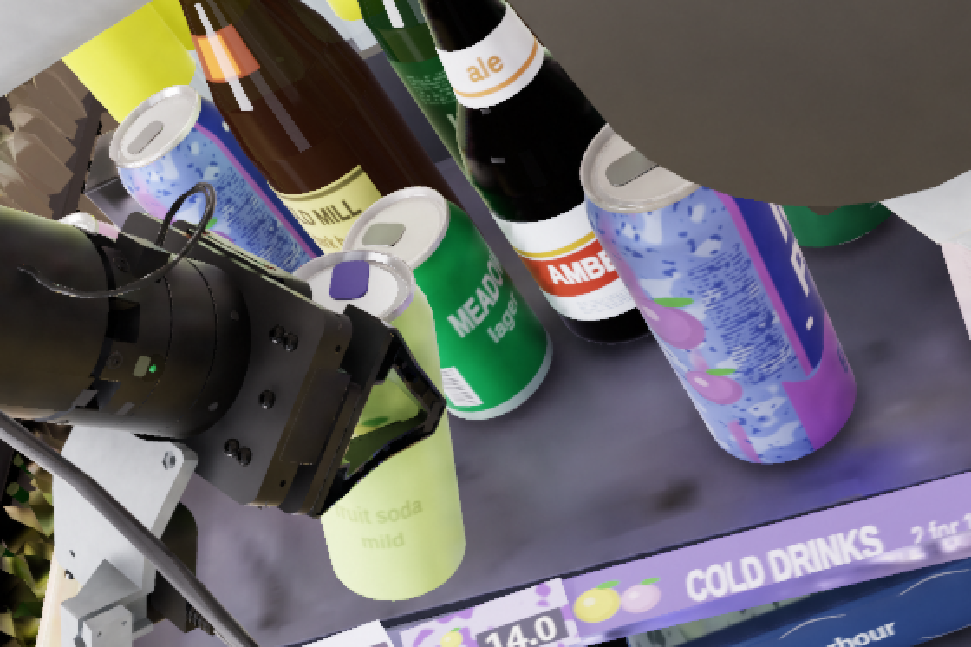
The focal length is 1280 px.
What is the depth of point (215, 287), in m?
0.39
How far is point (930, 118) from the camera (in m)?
0.16
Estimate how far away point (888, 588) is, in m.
0.67
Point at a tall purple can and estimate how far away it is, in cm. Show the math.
Pixel: (795, 373)
Opposite edges: (648, 324), (795, 237)
Size in the image = √((795 - 648)² + (324 - 237)²) = 171 px
Physical size ≈ 6.4 cm
Distance from the camera = focal length · physical size / size in the image = 1280 · 6.4 / 171 = 47.9 cm
